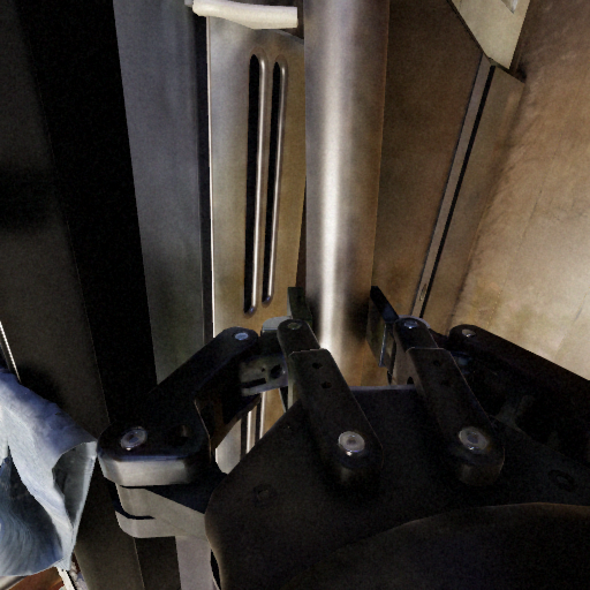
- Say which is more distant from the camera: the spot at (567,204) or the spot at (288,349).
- Comparing how far the spot at (567,204) and the spot at (288,349) are from the camera, the farther is the spot at (567,204).
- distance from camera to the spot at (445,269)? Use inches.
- The scene depth at the spot at (445,269) is 29.2 inches.
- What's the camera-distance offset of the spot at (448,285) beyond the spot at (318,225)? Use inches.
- The distance from the camera to the spot at (448,285) minus the distance to the spot at (318,225) comes out to 27.0 inches.
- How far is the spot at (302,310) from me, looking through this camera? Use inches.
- The camera is separated from the spot at (302,310) by 5.5 inches.
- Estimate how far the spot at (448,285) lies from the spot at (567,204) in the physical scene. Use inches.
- Measured point to point, the spot at (567,204) and the spot at (448,285) are 11.0 inches apart.
